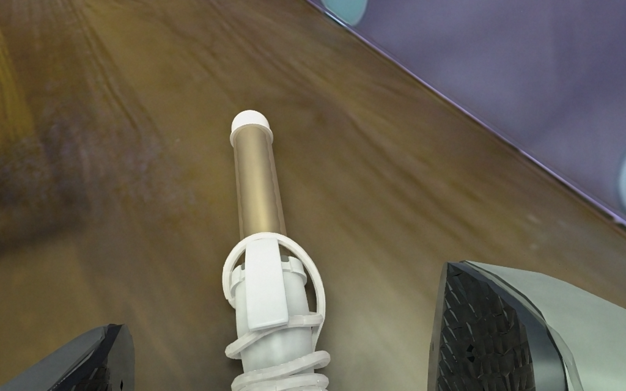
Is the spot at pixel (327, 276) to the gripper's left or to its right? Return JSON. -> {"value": "right"}
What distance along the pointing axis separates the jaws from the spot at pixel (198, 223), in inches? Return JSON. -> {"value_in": 5.1}
